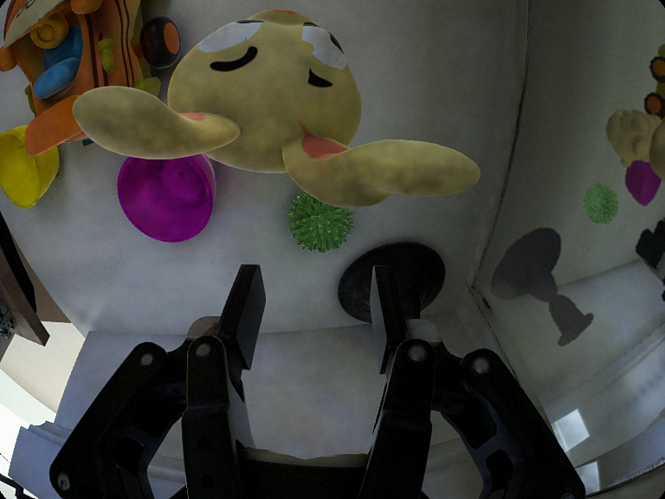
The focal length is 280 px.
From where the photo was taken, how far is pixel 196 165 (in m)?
0.123

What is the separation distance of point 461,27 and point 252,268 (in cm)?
17.4

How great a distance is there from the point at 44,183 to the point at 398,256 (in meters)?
0.263

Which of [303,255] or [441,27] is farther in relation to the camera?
[303,255]

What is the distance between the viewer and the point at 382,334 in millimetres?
88

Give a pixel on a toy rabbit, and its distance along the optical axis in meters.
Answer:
(243, 72), 0.051 meters

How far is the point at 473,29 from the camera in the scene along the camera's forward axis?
11.8 centimetres

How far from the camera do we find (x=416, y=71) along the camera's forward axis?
136mm

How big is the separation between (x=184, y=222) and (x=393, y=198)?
0.453 feet

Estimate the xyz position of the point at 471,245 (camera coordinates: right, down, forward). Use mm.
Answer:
(118, -3, 221)

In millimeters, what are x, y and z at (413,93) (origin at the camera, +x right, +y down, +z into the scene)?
(47, -92, 144)

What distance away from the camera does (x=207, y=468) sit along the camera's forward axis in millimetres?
42

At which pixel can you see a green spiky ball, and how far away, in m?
(317, 230), 0.155 m

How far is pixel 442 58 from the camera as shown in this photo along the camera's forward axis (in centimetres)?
13.1

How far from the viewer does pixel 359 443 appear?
0.176 metres

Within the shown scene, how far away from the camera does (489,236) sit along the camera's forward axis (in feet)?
0.663

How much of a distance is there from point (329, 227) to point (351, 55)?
9.8 centimetres

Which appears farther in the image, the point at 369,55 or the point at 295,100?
the point at 369,55

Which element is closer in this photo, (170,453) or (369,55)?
(369,55)
